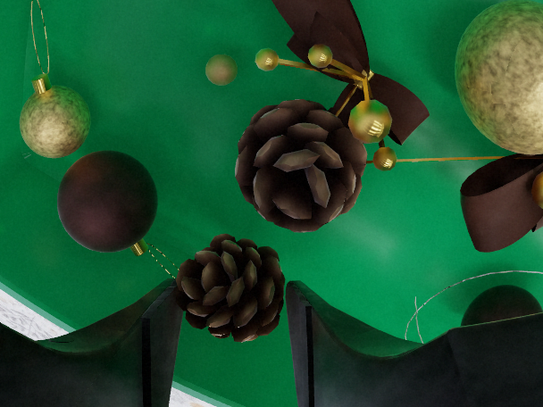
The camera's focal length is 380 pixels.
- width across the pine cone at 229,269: 0.038 meters
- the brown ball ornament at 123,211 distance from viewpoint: 0.128 meters
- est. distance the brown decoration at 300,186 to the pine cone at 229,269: 0.037 meters
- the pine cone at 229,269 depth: 0.120 meters
